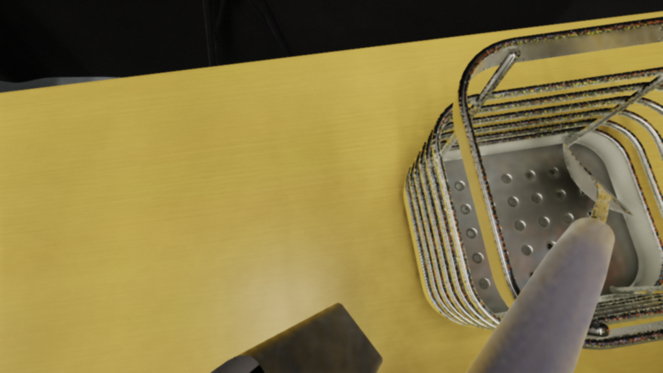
Say the depth of the wire cutlery holder seen at (514, 207). Report lengths in centimetres. 18.8 centimetres or so.
Guess how far the utensil seen at (533, 335) is from the lens. Report lengths in centimetres. It's about 6.4 centimetres away.
Compute the norm of the vector from the utensil seen at (533, 335) to the wire cutlery holder seen at (514, 207). Report lengths in centimetres. I get 13.5 centimetres.
What's the depth of the surface at (612, 245) in this frame? Report lengths in centimetres. Maybe 9.5 centimetres.
what is distance between the surface at (612, 245) and the surface at (438, 0)
Report lengths in centimetres. Estimated: 56.9 centimetres.
